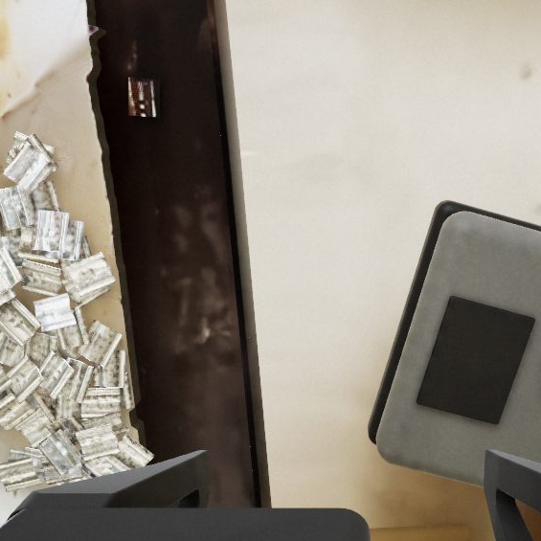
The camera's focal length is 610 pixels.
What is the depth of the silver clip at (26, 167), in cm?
25.4
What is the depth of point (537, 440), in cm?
106.5
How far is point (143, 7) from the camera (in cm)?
28.0
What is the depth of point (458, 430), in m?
1.061
